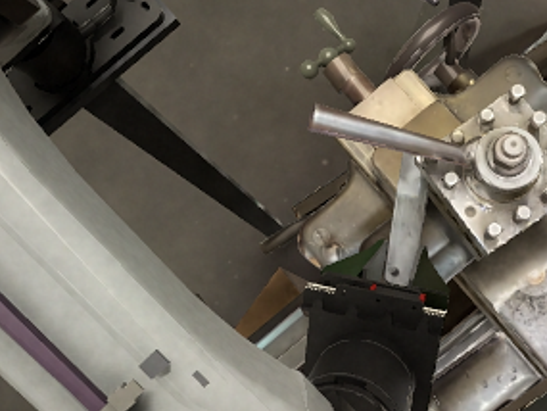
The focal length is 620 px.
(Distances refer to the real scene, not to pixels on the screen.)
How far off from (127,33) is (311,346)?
0.37m

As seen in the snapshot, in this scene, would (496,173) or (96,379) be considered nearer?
(96,379)

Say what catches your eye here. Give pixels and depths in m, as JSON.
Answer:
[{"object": "lathe carriage", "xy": [515, 166], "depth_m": 0.336}]

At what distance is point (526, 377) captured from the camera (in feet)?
1.50

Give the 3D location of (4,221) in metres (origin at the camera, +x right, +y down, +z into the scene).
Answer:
(-0.068, 0.005, 0.166)

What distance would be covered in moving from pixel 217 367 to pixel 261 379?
16 mm

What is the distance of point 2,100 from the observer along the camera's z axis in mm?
188

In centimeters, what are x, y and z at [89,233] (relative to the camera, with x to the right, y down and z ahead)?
(-4.9, 0.8, 17.1)

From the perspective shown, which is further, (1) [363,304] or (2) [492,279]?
(2) [492,279]

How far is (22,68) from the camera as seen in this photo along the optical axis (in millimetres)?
549

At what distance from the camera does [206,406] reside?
0.17 meters

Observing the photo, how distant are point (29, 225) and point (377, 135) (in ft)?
0.74

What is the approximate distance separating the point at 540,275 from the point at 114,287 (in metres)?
0.36

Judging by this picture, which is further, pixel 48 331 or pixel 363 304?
pixel 363 304

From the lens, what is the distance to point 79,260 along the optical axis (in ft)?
0.55

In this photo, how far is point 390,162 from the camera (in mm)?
482

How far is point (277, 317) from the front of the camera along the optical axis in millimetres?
529

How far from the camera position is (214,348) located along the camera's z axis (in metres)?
0.18
